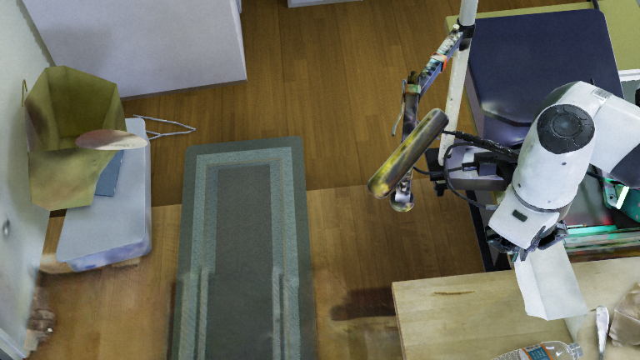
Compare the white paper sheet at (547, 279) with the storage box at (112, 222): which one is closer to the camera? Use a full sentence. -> Of the white paper sheet at (547, 279) and the storage box at (112, 222), nearest the camera position is the white paper sheet.
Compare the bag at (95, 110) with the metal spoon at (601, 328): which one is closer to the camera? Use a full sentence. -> Of the bag at (95, 110) and the metal spoon at (601, 328), nearest the camera position is the metal spoon.
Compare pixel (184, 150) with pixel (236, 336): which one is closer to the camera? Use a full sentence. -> Of pixel (184, 150) and pixel (236, 336), nearest the camera position is pixel (236, 336).
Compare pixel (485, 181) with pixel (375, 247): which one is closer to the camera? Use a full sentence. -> Of pixel (485, 181) and pixel (375, 247), nearest the camera position is pixel (485, 181).
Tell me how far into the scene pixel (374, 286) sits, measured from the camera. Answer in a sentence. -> The distance between the camera and pixel (374, 286) comes out to 2.33 m.
